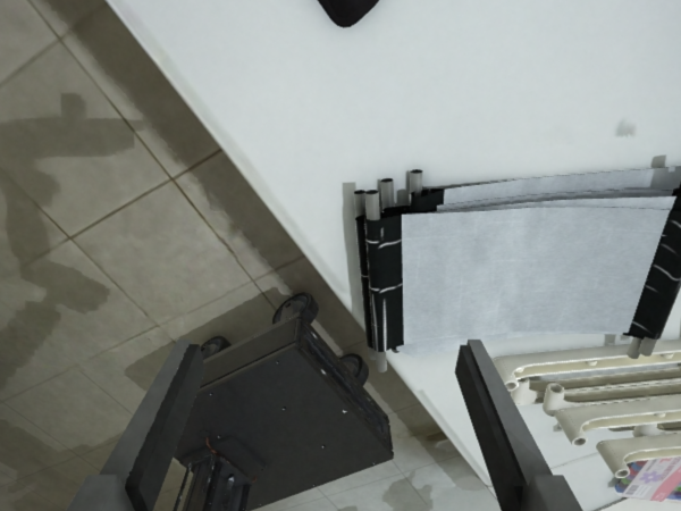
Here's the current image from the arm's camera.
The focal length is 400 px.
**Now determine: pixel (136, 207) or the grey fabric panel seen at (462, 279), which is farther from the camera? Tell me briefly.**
Pixel (136, 207).

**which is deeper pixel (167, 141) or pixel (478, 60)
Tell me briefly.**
Pixel (167, 141), I'd say.

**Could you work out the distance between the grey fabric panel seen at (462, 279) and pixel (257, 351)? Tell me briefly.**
About 78.5 cm, straight-line.

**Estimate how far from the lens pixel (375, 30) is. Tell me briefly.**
The camera is 26.3 cm from pixel (375, 30).

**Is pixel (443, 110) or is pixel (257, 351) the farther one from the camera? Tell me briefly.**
Pixel (257, 351).

